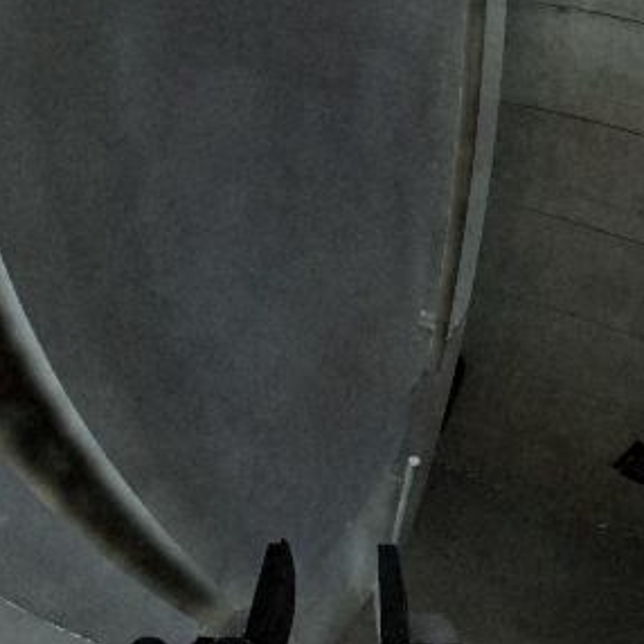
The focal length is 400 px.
From this vantage point, how far off is the point at [163, 185]? A rough figure will do. Tell me briefly. Close to 7cm.
From this vantage point, how far off is the point at [381, 332]? A rough figure will do. Tell me briefly. Close to 20cm.
From this vantage point, how far off is the point at [208, 271]? A rough figure will do. Tell me briefly. Close to 9cm.
From this vantage point, how far off is the point at [404, 309]? A rough figure will do. Tell me briefly. Close to 21cm.
From this vantage point, how far off is the point at [318, 437]? A rough figure will do. Tell me briefly. Close to 17cm.
From this vantage point, how far off is the point at [149, 165]? A rough figure will do. Tell me briefly. Close to 7cm.
